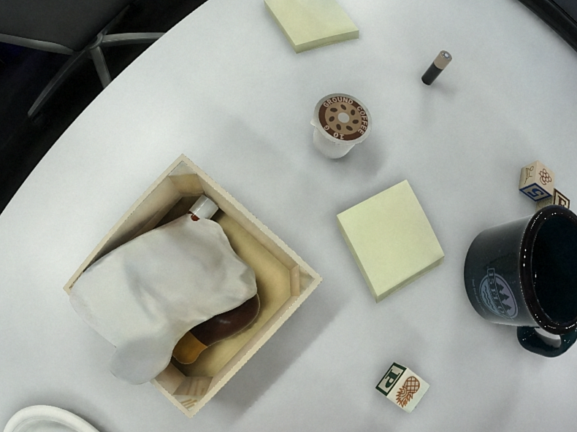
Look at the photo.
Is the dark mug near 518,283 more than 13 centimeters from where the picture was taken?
yes
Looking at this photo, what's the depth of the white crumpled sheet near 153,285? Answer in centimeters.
approx. 23.3 centimeters
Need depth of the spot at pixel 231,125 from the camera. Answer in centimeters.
approx. 31.5 centimeters
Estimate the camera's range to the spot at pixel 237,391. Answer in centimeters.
approx. 26.5 centimeters
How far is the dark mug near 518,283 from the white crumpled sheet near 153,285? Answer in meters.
approx. 0.271 meters
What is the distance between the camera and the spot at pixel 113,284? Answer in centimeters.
approx. 21.6 centimeters
